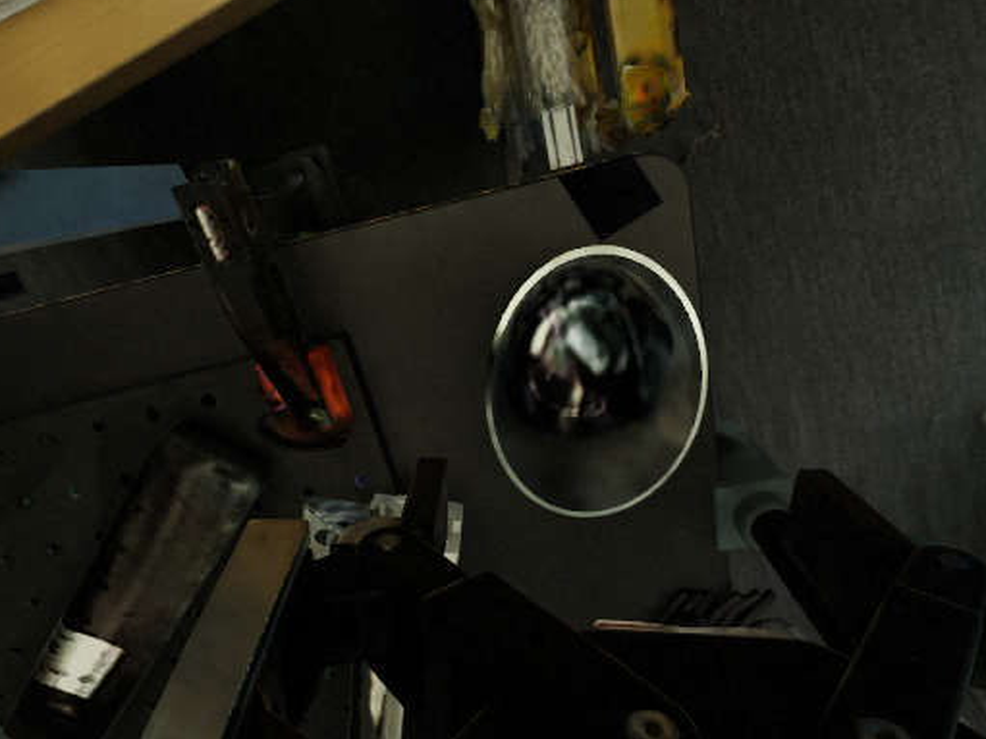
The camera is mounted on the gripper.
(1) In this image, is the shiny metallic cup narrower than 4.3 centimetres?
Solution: no
